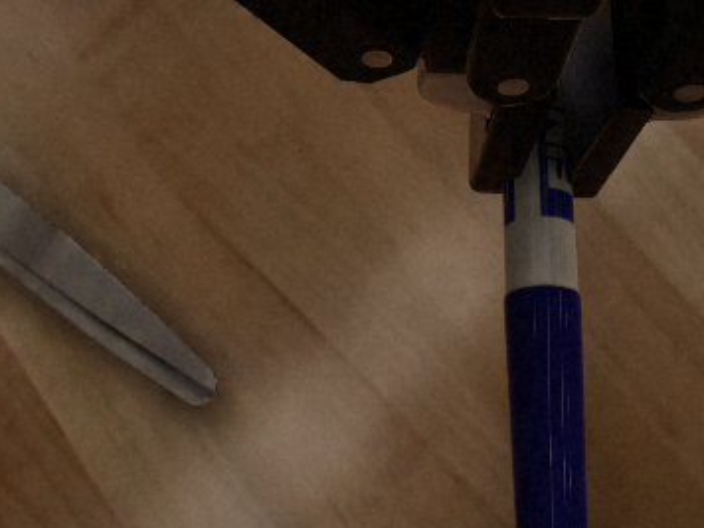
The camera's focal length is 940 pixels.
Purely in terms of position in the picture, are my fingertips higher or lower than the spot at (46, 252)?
higher
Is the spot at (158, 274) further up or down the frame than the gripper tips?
down
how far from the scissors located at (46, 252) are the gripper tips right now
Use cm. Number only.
11.2
